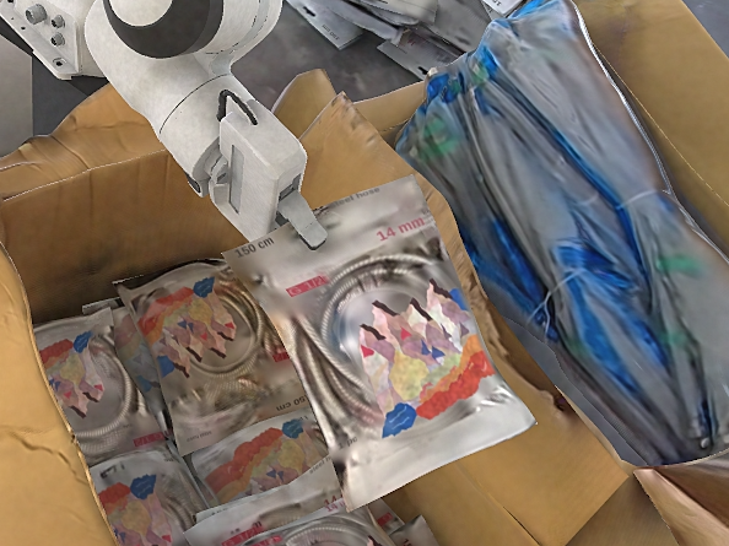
For the log: distance between point (312, 299) and point (554, 226), in inches?
Just about 23.1 inches.
What's the straight distance from point (586, 530) over to point (394, 190), in inches?
My estimate is 15.5 inches.
Give me the depth of point (427, 524). Report lengths in inches.
I'd say 54.2 inches.
Of point (586, 530) and point (554, 226), which is a longer way from the camera?
My answer is point (554, 226).
Compute the depth of point (516, 21) in camera coordinates. Report lengths in inches.
Point (516, 21) sits about 60.5 inches away.
What's the camera's distance to point (394, 190), in inches?
I'd say 42.5 inches.
Camera distance of point (312, 299), in inches?
Estimated at 40.4 inches.
